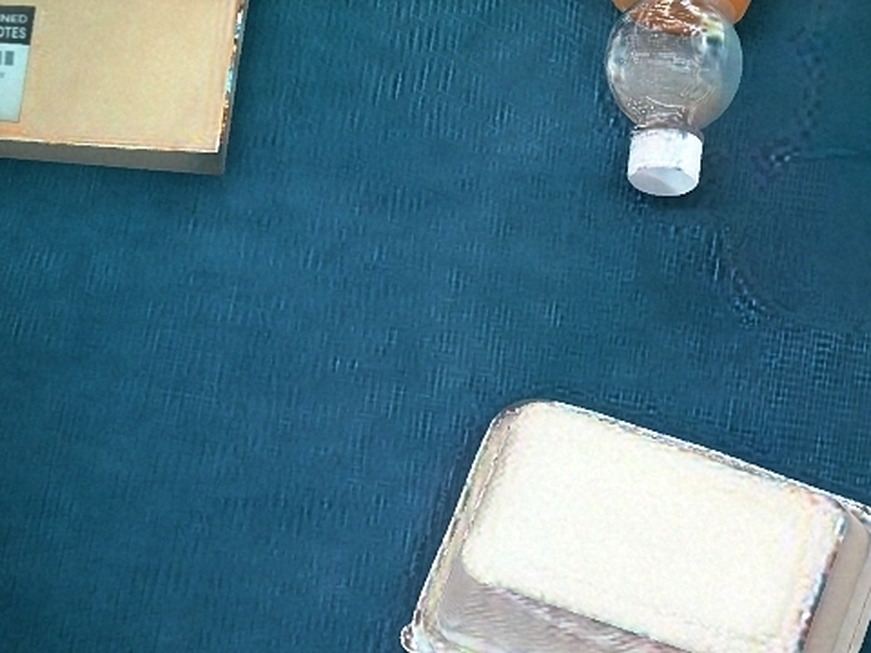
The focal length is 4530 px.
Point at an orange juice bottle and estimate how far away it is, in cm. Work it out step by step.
Position in the image: (679, 84)
Edge pixels: (604, 63), (742, 73)
Size in the image = sqrt((742 - 604)^2 + (73 - 63)^2) = 138 px
True size: about 5.8 cm
Distance = focal length * true size / size in the image = 4530 * 5.8 / 138 = 190.4 cm
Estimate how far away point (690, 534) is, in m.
1.79
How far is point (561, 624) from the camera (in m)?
1.79
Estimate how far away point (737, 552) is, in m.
1.79
